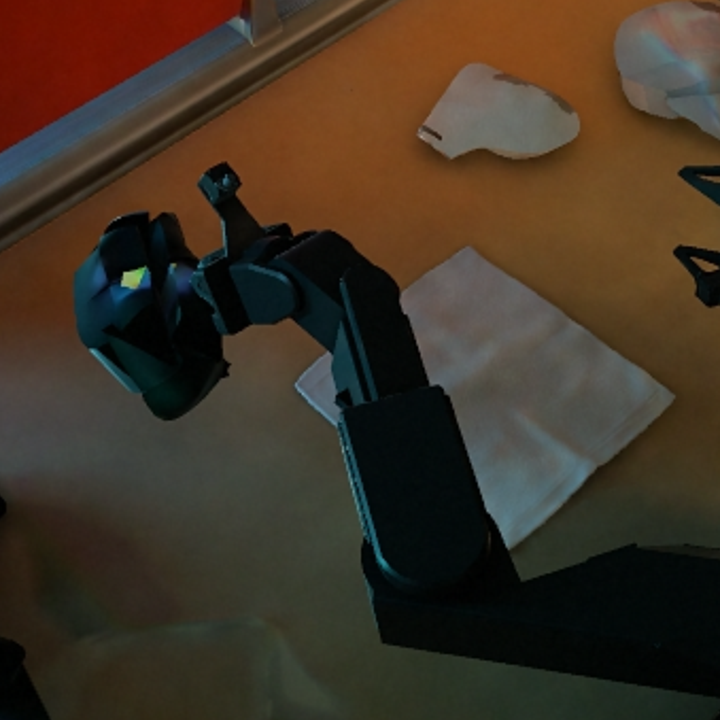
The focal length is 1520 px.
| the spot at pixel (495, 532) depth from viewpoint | 3.5 ft |
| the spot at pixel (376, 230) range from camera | 5.9 ft |
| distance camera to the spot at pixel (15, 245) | 5.6 ft |
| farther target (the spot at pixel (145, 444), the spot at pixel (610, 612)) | the spot at pixel (145, 444) |
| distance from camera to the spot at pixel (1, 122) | 5.5 ft |
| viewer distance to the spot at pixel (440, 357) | 5.5 ft |
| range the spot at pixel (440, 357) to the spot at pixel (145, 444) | 1.1 ft |
